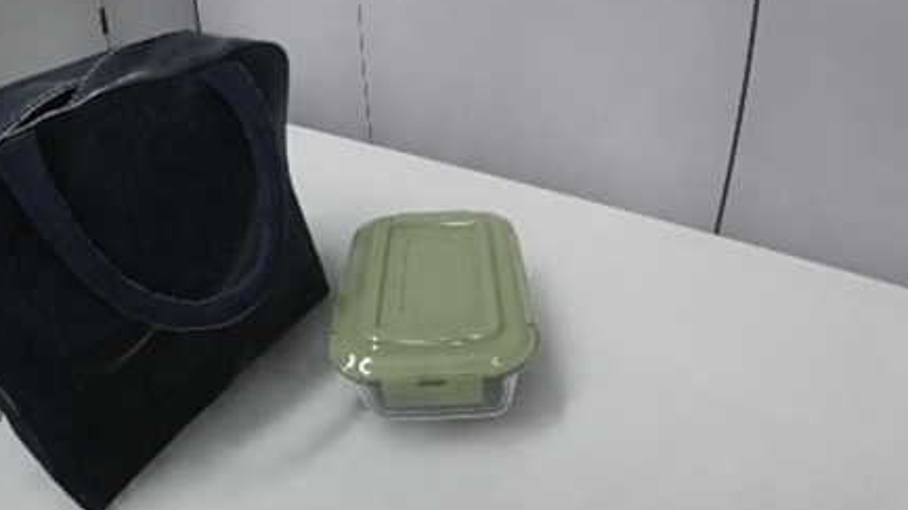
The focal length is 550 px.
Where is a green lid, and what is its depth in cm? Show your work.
Location: (466, 292)
Opposite edges: (333, 313), (532, 303)
Size in pixels = √((532 - 333)² + (313 - 303)²) = 199 px
Physical size ≈ 10.3 cm
Distance = focal length · physical size / size in pixels = 550 · 10.3 / 199 = 28.5 cm
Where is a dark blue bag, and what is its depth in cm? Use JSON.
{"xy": [15, 223], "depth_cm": 16.2}
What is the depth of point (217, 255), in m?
0.24
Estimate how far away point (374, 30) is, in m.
0.56
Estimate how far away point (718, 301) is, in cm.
36.4
